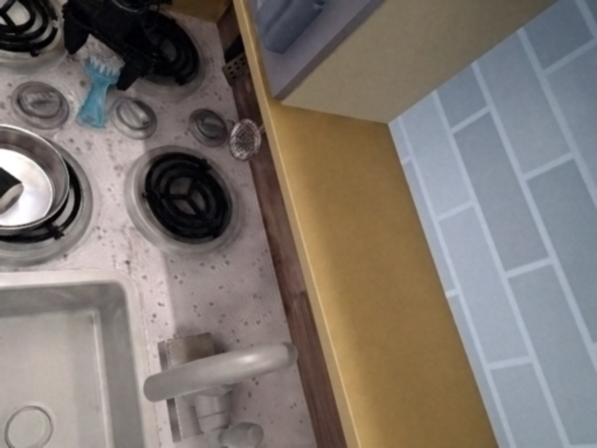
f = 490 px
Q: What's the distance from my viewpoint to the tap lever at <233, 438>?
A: around 39.7 cm
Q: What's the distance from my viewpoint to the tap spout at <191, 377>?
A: around 30.4 cm
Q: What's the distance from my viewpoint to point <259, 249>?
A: around 59.1 cm
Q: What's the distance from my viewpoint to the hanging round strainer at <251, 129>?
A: around 53.3 cm
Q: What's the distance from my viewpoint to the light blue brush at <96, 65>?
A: around 52.4 cm
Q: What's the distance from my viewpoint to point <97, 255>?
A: around 47.1 cm
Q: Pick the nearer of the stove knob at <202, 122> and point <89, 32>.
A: point <89, 32>
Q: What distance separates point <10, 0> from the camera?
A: around 50.5 cm
